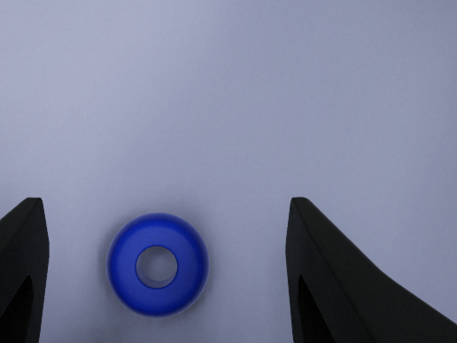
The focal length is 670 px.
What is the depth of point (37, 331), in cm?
12.2
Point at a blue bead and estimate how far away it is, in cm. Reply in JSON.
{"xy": [130, 248], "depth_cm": 17.5}
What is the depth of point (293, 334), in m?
0.123
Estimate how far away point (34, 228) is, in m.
0.119
